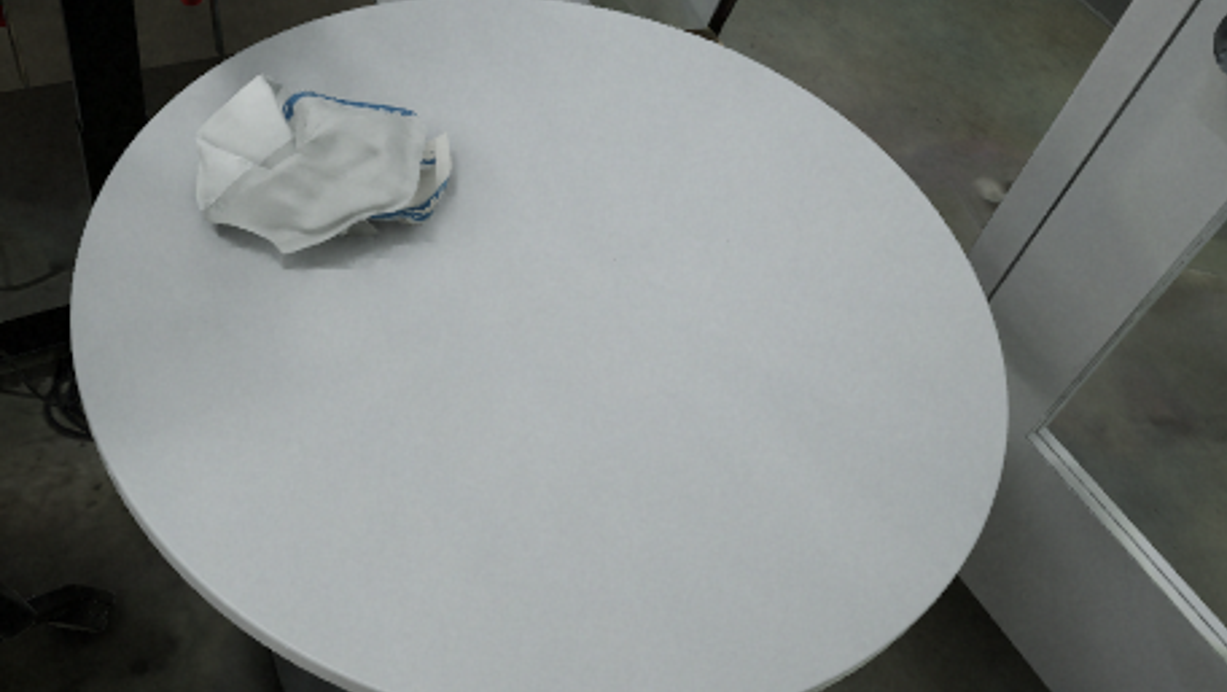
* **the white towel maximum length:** 22.3 centimeters
